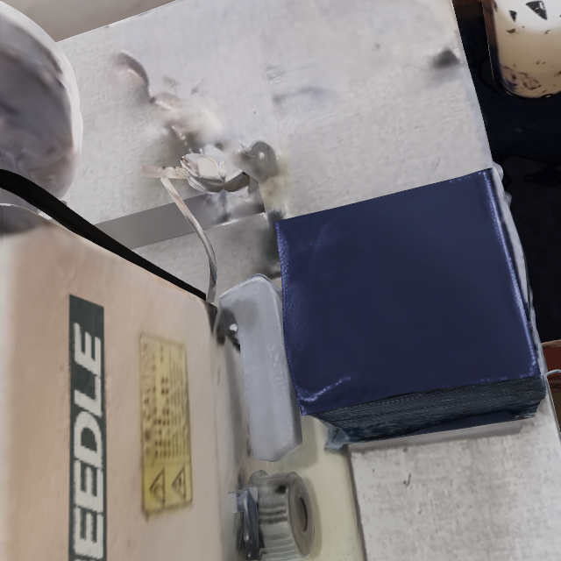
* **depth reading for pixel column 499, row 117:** 57.4 centimetres
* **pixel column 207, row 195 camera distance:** 41.8 centimetres
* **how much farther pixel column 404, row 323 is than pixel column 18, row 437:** 10.6 centimetres
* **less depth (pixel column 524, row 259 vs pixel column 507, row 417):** pixel column 524, row 259
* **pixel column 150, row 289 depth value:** 24.6 centimetres
